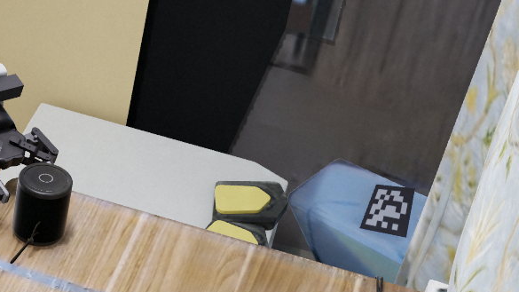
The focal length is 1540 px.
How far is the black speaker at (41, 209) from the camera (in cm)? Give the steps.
Real span ≈ 12.4 cm
Edge pixels: (36, 246), (48, 163)
Span in pixels = √((48 − 36)² + (246 − 163)²) = 84 px
Depth = focal length × real span / span in pixels = 1540 × 12.4 / 84 = 227.3 cm
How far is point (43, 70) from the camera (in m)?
3.58
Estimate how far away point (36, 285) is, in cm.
221.0
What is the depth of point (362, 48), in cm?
349.8
